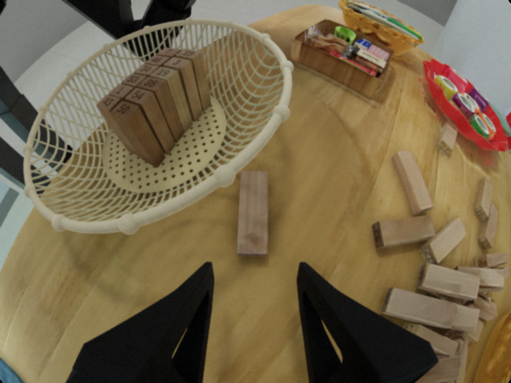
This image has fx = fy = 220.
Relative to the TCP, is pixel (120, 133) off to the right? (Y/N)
N

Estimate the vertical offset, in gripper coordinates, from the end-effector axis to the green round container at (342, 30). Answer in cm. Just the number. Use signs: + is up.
21.8

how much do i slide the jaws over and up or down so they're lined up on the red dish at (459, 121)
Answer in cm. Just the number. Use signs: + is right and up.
30.1, 9.0

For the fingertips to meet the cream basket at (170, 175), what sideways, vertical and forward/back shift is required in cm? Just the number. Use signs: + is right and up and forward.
-7.4, 2.0, 9.1

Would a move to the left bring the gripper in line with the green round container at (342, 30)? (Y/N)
N

